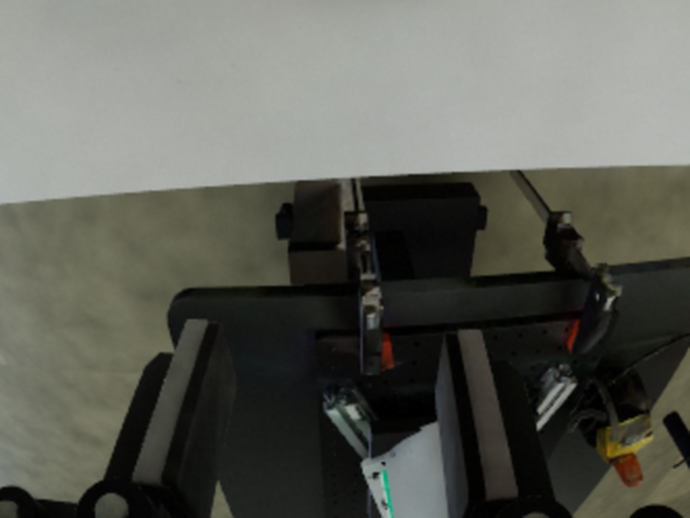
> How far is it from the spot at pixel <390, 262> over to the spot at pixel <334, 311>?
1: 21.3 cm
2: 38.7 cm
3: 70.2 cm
3: 70.2 cm
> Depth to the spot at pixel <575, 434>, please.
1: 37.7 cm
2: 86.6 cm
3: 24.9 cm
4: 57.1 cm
4: 57.1 cm
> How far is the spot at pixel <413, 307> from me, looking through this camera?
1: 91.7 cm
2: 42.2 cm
2: 42.2 cm
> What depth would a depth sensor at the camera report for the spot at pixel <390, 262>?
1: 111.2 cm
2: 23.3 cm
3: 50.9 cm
1: 111.2 cm
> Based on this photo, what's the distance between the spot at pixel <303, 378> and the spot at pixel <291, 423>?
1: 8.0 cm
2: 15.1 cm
1: 8.0 cm
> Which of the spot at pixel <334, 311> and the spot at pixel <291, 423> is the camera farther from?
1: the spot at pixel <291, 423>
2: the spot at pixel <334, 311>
1: the spot at pixel <291, 423>
